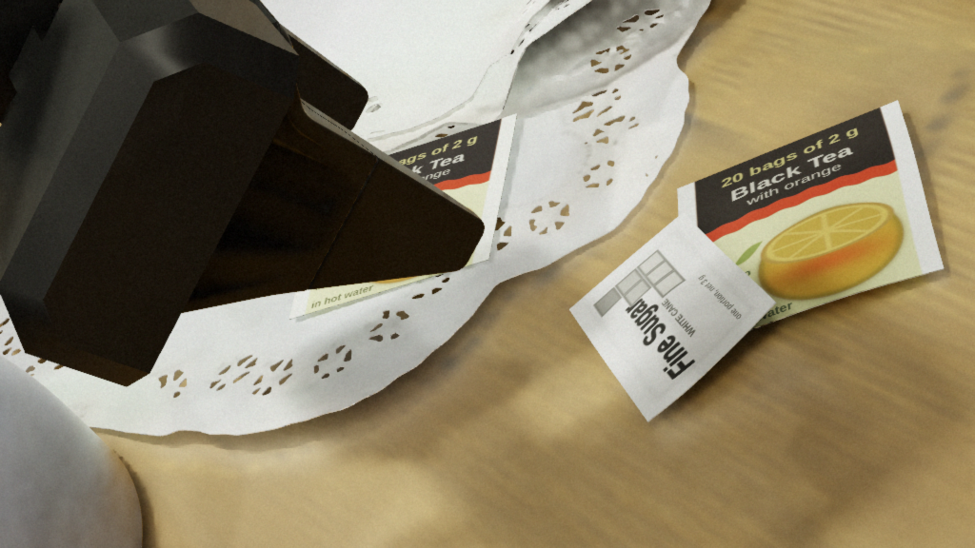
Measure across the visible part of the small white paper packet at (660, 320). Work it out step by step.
Real size ≈ 3.6 cm
Edge pixels: (608, 366), (732, 260)
Size in pixels = √((732 − 608)² + (366 − 260)²) = 163 px
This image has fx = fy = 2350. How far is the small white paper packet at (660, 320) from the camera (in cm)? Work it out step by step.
Distance from the camera = focal length × real size ÷ size in pixels = 2350 × 3.6 ÷ 163 = 51.9 cm
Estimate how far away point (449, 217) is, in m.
0.444
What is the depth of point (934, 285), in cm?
49.8
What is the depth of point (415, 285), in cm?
57.6
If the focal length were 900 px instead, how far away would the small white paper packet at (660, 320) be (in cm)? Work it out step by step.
Distance from the camera = focal length × real size ÷ size in pixels = 900 × 3.6 ÷ 163 = 19.9 cm
